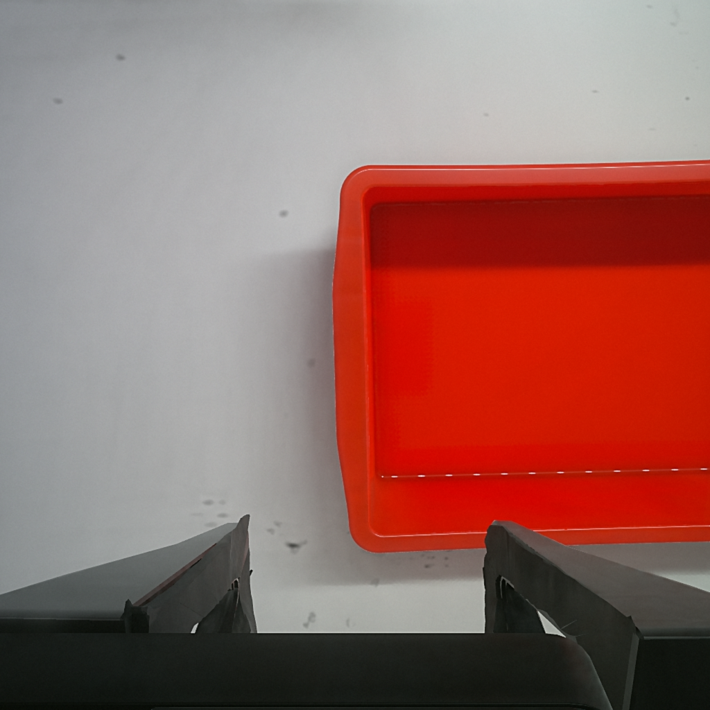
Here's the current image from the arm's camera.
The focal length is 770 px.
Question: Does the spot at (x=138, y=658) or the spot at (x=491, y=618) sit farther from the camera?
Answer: the spot at (x=491, y=618)

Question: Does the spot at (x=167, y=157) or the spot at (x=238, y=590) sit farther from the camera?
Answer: the spot at (x=167, y=157)

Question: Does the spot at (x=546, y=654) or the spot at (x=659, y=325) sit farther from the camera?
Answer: the spot at (x=659, y=325)

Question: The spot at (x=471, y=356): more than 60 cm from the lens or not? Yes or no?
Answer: no

